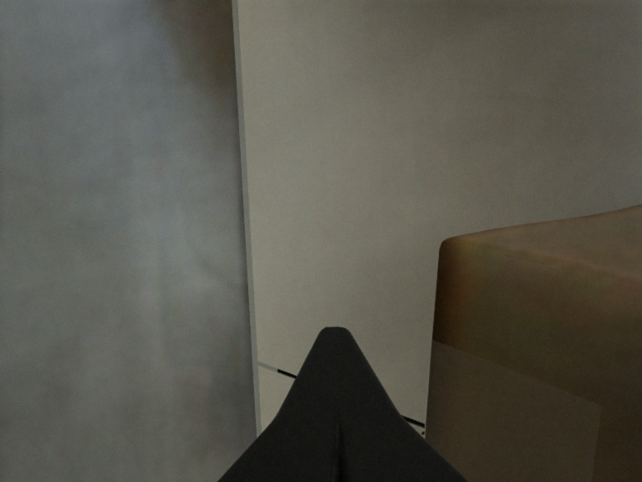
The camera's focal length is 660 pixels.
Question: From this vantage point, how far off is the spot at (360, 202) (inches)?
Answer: Roughly 13.9 in from the viewpoint.

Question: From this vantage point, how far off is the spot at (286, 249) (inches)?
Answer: Roughly 16.1 in from the viewpoint.

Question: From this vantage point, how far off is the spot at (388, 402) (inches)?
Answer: Roughly 3.3 in from the viewpoint.

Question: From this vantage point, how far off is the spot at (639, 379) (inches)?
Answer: Roughly 4.0 in from the viewpoint.

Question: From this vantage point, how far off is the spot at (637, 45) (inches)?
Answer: Roughly 9.3 in from the viewpoint.

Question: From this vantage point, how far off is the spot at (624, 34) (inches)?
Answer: Roughly 9.4 in from the viewpoint.

